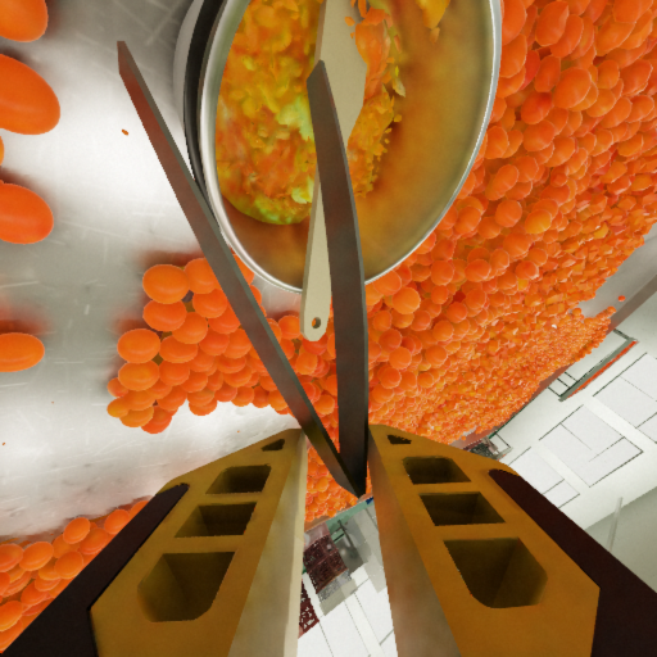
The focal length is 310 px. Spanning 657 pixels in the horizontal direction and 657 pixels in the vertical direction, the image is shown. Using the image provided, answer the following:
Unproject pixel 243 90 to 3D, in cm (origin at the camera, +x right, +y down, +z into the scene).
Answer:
(-4.4, -12.3, 15.8)

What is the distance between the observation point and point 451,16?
14.1 cm

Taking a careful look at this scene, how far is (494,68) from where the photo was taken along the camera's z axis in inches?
5.79

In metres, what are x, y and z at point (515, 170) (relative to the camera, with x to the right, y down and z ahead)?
(0.189, -0.160, 0.309)

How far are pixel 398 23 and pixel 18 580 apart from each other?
65.7 cm

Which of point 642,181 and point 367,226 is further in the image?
point 642,181

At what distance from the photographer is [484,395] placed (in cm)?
109.3

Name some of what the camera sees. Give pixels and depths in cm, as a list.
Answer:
- flat strip [177,173]: 6.5 cm

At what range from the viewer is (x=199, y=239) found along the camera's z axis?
7.3 centimetres

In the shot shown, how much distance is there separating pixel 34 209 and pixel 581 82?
395mm

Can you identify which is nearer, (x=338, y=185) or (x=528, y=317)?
(x=338, y=185)

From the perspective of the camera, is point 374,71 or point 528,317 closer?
point 374,71

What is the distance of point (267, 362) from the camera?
3.10 inches

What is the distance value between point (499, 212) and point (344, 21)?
270 millimetres

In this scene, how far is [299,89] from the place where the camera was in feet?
0.539

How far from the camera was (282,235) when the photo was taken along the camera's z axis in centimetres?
21.6

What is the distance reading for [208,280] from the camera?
24.0 centimetres

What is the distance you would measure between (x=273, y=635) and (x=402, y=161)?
24.2cm
